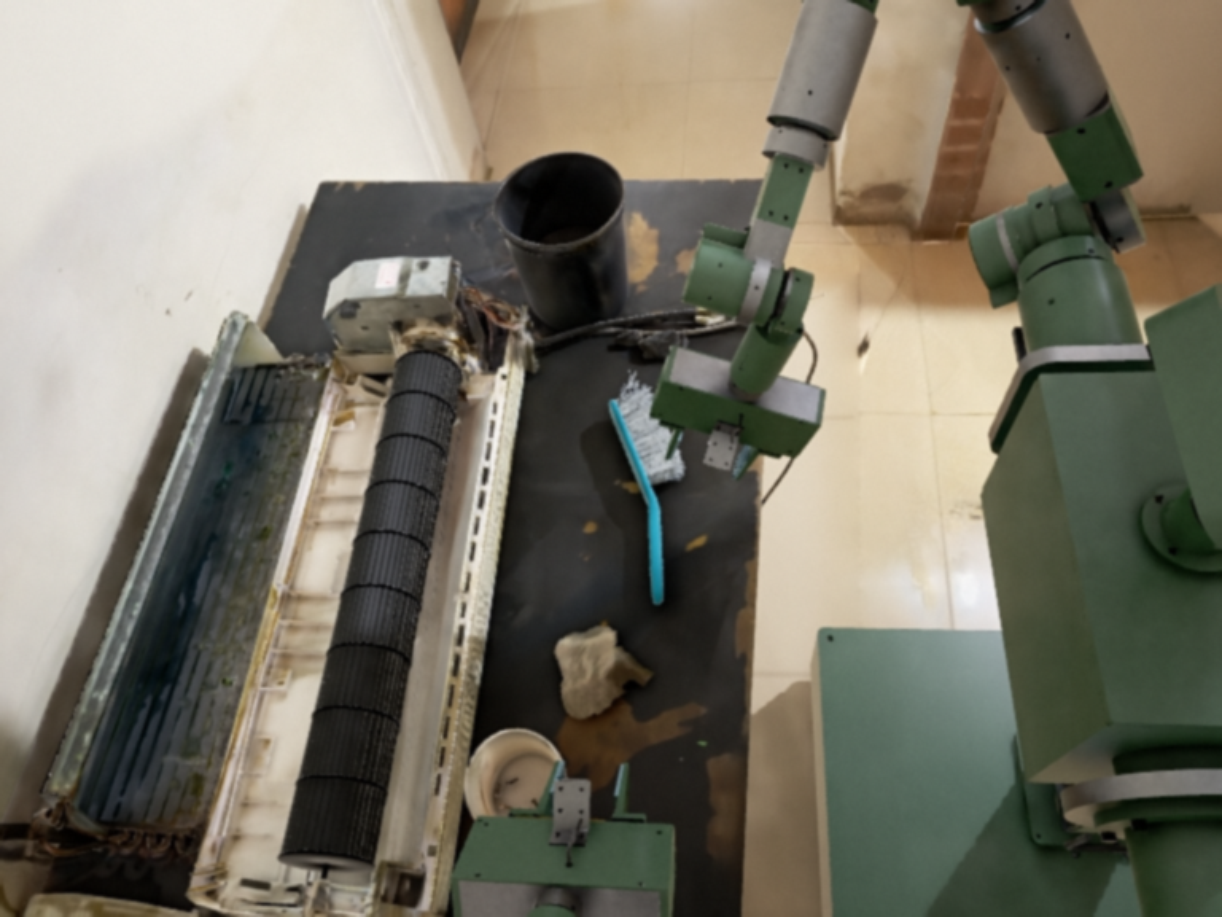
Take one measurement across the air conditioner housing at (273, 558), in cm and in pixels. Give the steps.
True size ≈ 72.4 cm
Opposite edges: (216, 910), (306, 358)
Size in pixels = sqrt((306 - 216)^2 + (910 - 358)^2) = 559 px
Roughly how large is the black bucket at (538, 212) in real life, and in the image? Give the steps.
True size ≈ 24.2 cm
Opposite edges: (547, 154), (590, 324)
Size in pixels = sqrt((590 - 547)^2 + (324 - 154)^2) = 175 px
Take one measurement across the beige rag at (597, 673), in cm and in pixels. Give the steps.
True size ≈ 9.5 cm
Opposite edges: (572, 633), (614, 698)
Size in pixels = sqrt((614 - 572)^2 + (698 - 633)^2) = 77 px
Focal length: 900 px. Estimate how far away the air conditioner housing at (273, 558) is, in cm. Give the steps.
Distance from the camera = focal length * true size / size in pixels = 900 * 72.4 / 559 = 116.6 cm
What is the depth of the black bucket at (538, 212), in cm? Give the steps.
Distance from the camera = focal length * true size / size in pixels = 900 * 24.2 / 175 = 124.5 cm
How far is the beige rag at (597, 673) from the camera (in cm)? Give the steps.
Distance from the camera = focal length * true size / size in pixels = 900 * 9.5 / 77 = 111.0 cm
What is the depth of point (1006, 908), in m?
1.333
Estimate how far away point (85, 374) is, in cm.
108.4
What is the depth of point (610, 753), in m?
1.021
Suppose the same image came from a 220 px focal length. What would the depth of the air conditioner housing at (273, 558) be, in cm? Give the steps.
Distance from the camera = focal length * true size / size in pixels = 220 * 72.4 / 559 = 28.5 cm
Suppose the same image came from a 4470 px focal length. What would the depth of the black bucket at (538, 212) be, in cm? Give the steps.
Distance from the camera = focal length * true size / size in pixels = 4470 * 24.2 / 175 = 618.1 cm
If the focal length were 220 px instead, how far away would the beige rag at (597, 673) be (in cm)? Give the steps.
Distance from the camera = focal length * true size / size in pixels = 220 * 9.5 / 77 = 27.1 cm
